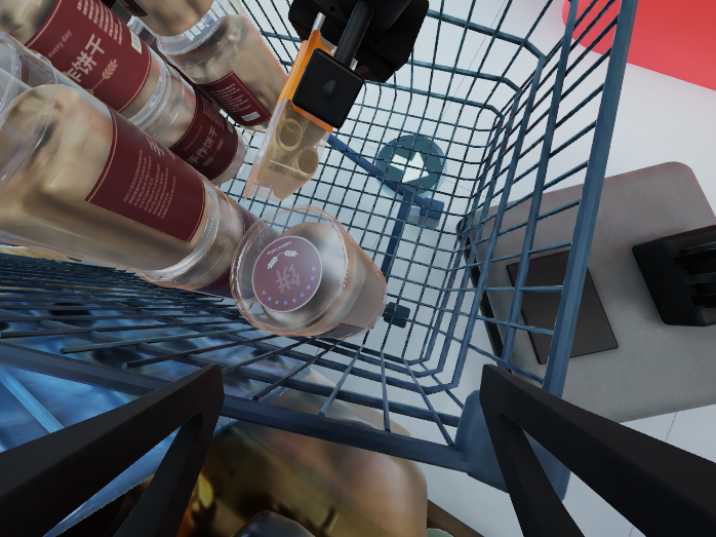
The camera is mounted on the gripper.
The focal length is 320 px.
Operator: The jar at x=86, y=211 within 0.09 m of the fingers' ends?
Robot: No.
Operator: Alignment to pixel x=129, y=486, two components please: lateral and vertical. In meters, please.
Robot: 0.185 m left / 0.192 m down.
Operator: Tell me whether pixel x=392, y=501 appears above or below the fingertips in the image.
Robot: Below.
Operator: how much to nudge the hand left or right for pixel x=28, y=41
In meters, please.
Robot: 0.268 m left.
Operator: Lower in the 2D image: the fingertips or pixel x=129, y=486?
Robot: Pixel x=129, y=486.
